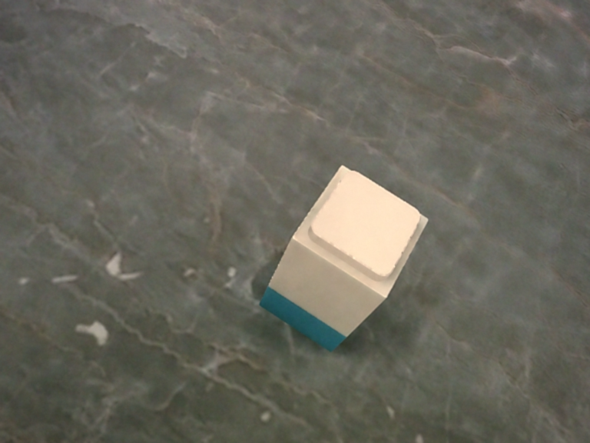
the point at (103, 88) depth (centimeters) = 25
the point at (462, 315) depth from viewpoint (centimeters) = 24
line length the point at (326, 365) to the point at (212, 111) (centimeters) = 12
the point at (212, 111) distance to camera (centimeters) = 25
spatial distance the point at (355, 361) to the point at (103, 88) (centimeters) = 15
farther from viewpoint the point at (306, 296) vs the point at (124, 179) = point at (124, 179)
distance camera to the point at (355, 361) (centimeters) = 22
